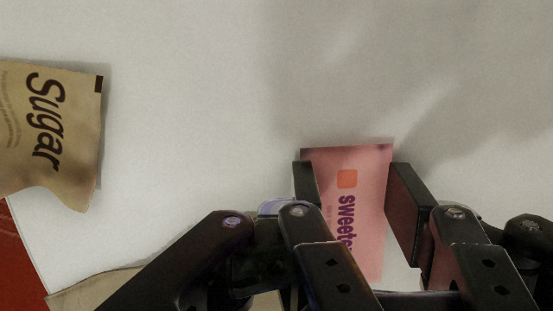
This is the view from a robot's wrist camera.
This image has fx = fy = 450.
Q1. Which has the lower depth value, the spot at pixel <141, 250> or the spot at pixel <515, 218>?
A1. The spot at pixel <515, 218>.

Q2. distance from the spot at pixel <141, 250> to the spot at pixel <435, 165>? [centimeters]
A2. 12.1 centimeters.

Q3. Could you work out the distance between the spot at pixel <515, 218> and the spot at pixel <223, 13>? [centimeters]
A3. 10.9 centimeters.

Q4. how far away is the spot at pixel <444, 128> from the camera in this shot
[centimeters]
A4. 16.7 centimeters.

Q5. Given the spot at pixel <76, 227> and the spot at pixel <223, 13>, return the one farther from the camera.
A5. The spot at pixel <76, 227>.

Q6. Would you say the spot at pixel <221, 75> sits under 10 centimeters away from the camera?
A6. No.

